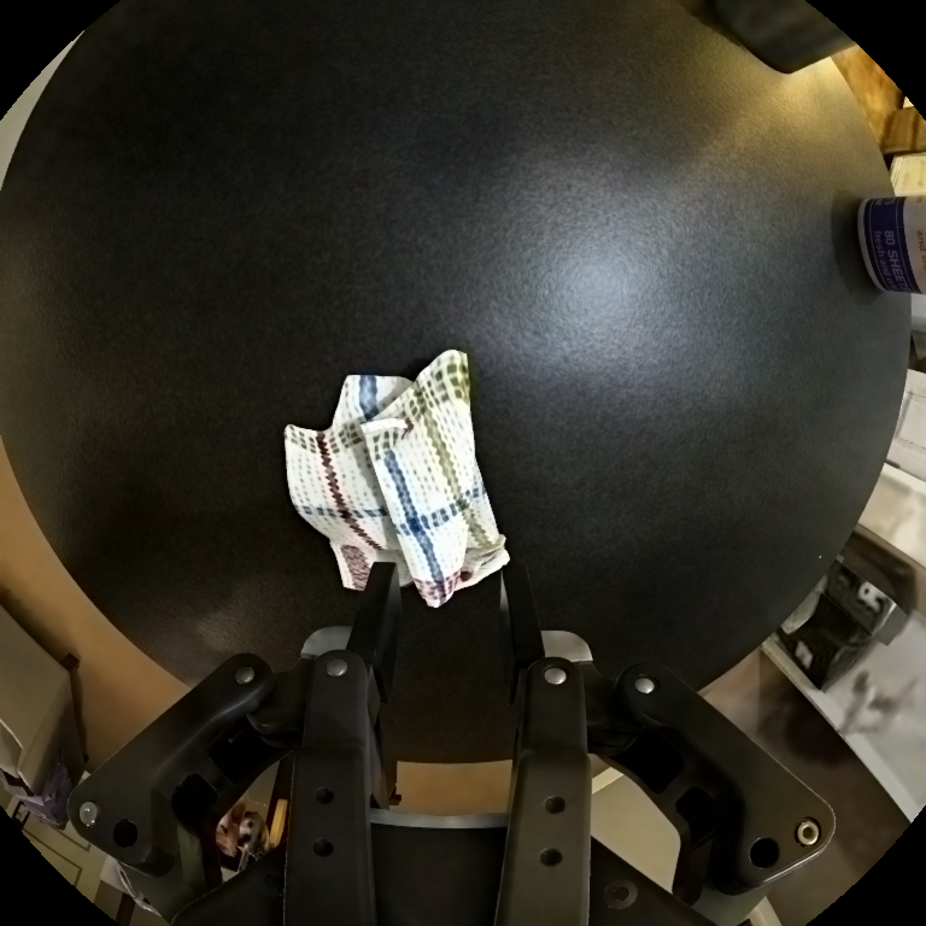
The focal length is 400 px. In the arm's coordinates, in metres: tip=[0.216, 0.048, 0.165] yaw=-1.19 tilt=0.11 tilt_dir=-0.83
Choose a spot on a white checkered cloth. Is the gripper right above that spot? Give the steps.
White checkered cloth: pixel (434, 517)
Going straight down, the gripper lands at: (437, 478)
Offset right in the image ≈ -0.003 m
Offset up in the image ≈ -0.020 m
Image right, in the arm's axes = (cos(yaw), sin(yaw)) = (cos(-1.19), sin(-1.19)) = (0.372, -0.928)
Image up, in the arm's axes = (-sin(yaw), cos(yaw)) = (0.928, 0.372)
Move = offset right × image right + offset up × image up = -0.003 × (0.372, -0.928) + (-0.020) × (0.928, 0.372) = (-0.020, -0.005) m
Goal = tip + move = (0.216, 0.048) + (-0.020, -0.005) = (0.196, 0.043) m
Length of the move = √((-0.020)² + (-0.005)²) = 0.021 m
Lined up (within 0.02 m)? 0.021 ≥ 0.02, so no
